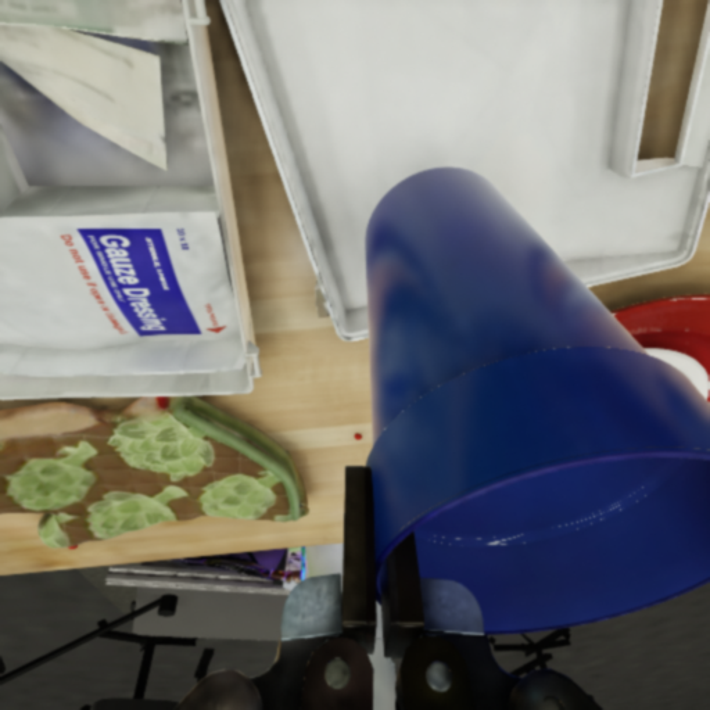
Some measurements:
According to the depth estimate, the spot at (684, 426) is 8.4 centimetres from the camera.
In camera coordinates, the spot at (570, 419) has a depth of 8.4 centimetres.
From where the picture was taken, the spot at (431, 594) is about 9.7 centimetres away.
